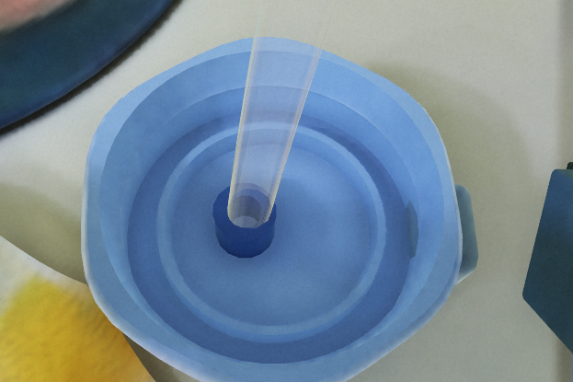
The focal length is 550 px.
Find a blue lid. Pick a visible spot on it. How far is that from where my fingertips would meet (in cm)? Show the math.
Where the fingertips would meet: at (269, 232), depth ≈ 8.4 cm
Blue lid: at (348, 200), depth ≈ 10.6 cm
Forward = object depth − fingertip depth = 10.6 − 8.4 = 2.2 cm
Right of the fingertips ≈ 1.4 cm
Down from the fingertips ≈ -0.7 cm
Straight-line distance = √(forward² + right² + down²) = √(2.2² + 1.4² + (-0.7)²) = 2.7 cm
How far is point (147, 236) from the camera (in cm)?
10.0
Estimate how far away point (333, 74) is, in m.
0.098
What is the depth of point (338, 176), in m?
0.108
